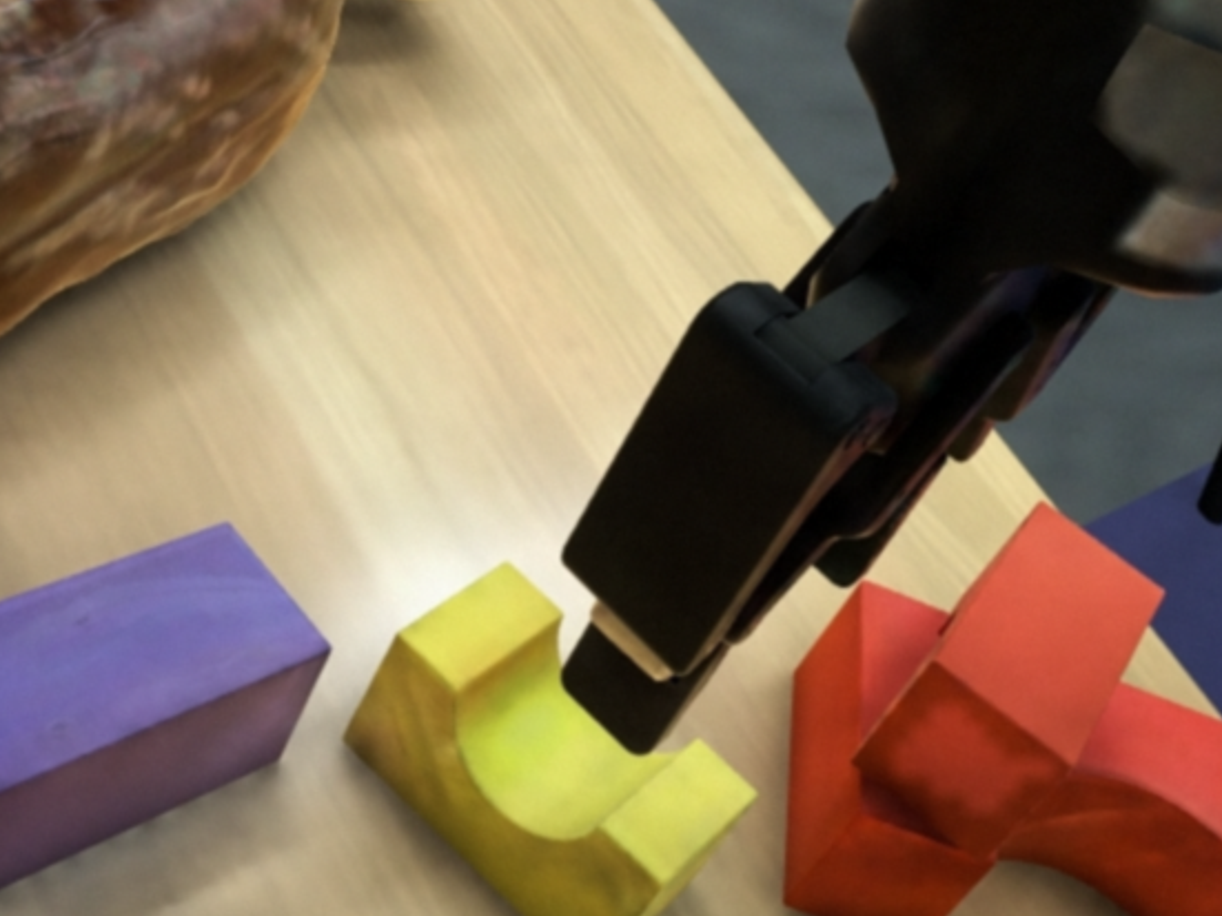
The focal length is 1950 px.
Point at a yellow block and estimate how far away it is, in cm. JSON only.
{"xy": [650, 821], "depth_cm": 39.1}
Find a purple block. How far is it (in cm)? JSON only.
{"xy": [85, 666], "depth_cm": 35.7}
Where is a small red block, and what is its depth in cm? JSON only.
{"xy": [974, 761], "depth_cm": 41.1}
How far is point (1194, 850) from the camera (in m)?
0.471
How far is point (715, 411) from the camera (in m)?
0.264
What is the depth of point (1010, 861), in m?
0.484
